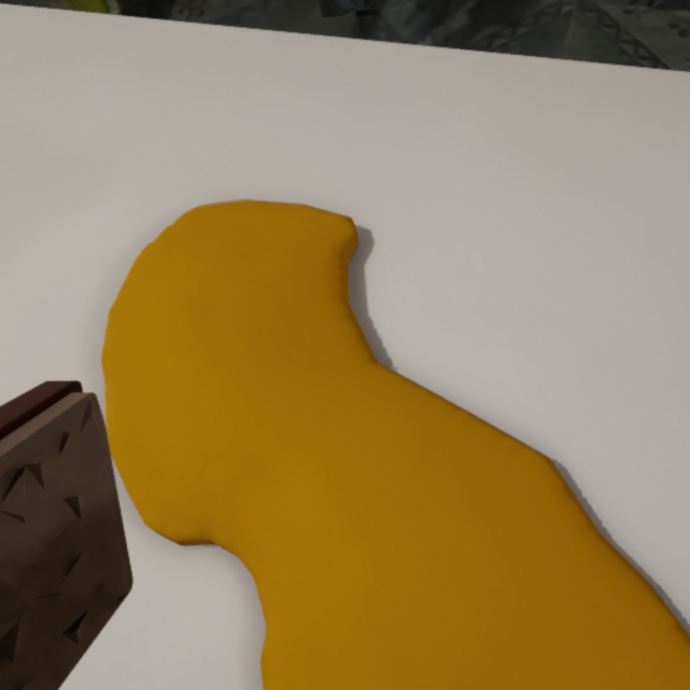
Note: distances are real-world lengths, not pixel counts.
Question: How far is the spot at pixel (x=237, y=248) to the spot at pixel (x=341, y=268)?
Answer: about 54 millimetres

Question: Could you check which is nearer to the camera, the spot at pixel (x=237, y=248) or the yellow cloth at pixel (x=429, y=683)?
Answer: the yellow cloth at pixel (x=429, y=683)

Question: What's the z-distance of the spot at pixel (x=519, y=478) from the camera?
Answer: about 314 millimetres

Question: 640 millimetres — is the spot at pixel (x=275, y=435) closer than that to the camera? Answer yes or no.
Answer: yes

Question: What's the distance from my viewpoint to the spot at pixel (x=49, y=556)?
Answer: about 66 millimetres

